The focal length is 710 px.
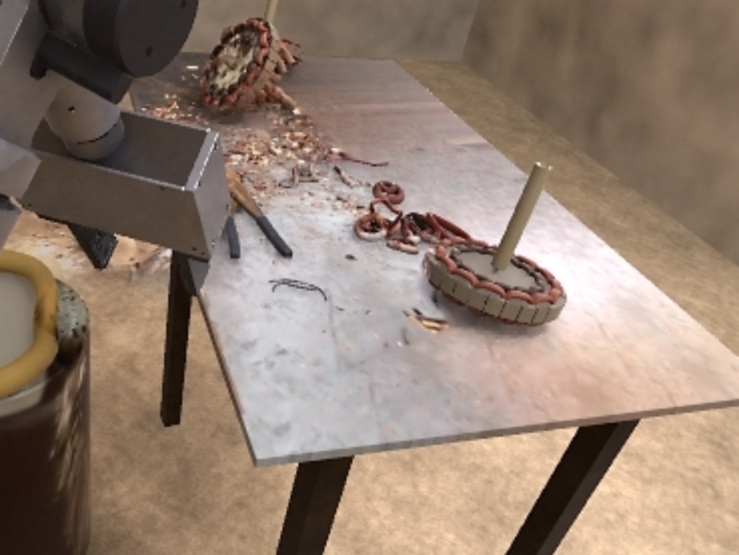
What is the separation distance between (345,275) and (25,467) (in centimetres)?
63.6

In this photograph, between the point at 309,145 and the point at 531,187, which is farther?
the point at 309,145

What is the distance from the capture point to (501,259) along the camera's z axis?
0.792 m

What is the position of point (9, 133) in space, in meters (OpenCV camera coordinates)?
(-0.150, -0.061, 0.279)

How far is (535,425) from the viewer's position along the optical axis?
0.675 meters

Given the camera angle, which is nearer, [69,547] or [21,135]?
[21,135]

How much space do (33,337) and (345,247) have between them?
53.0 centimetres

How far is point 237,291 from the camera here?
28.98 inches

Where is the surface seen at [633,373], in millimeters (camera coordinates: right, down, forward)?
(263, 99, 773)

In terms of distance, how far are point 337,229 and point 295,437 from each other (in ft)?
1.173

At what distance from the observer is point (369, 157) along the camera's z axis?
1.084m

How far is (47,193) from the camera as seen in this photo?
17.20 inches

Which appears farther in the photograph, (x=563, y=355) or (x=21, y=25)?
(x=563, y=355)

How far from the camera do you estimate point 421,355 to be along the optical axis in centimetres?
71.8

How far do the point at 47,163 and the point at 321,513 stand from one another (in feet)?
1.769

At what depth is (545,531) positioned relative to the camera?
1027 mm

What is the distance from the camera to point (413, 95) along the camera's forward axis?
4.430 ft
